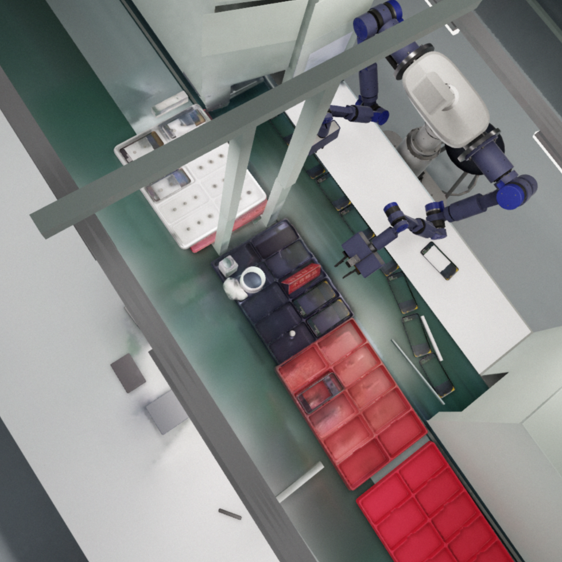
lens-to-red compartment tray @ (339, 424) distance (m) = 2.07
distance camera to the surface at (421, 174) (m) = 2.85
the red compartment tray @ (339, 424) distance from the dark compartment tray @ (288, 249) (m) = 0.70
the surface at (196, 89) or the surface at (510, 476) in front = surface at (510, 476)
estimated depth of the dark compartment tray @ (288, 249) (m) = 2.20
